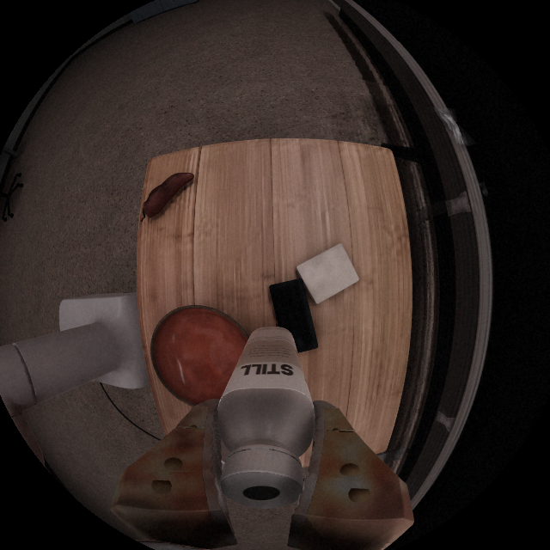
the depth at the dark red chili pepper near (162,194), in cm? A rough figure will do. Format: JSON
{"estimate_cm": 34}
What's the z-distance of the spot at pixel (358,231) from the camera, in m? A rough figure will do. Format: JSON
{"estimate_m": 0.38}
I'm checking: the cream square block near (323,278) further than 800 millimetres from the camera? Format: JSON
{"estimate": false}
